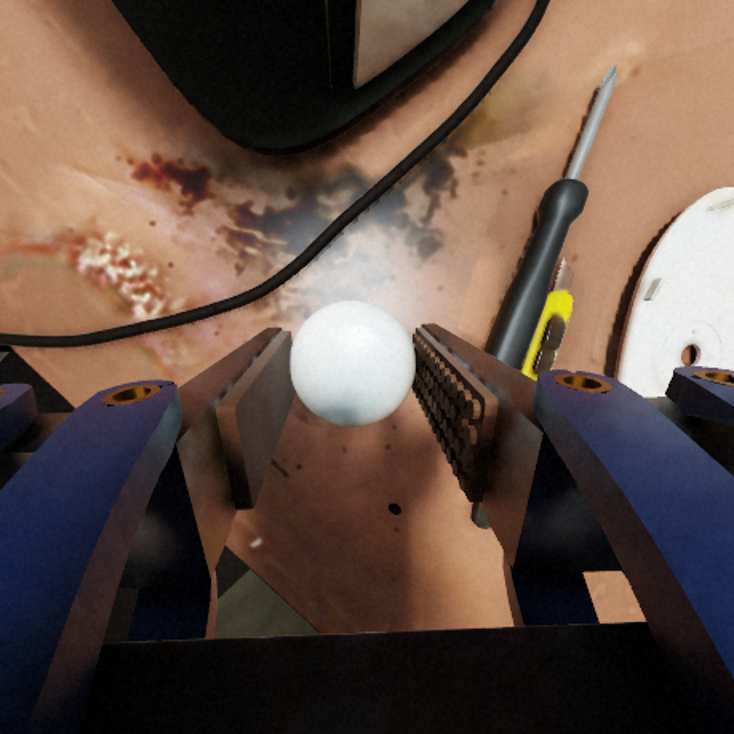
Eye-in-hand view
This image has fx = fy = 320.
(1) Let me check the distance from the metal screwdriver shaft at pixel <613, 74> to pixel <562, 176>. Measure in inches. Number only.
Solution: 1.8
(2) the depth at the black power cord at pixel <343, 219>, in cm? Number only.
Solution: 17.4
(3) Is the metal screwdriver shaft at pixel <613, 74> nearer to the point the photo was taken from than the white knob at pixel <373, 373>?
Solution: no
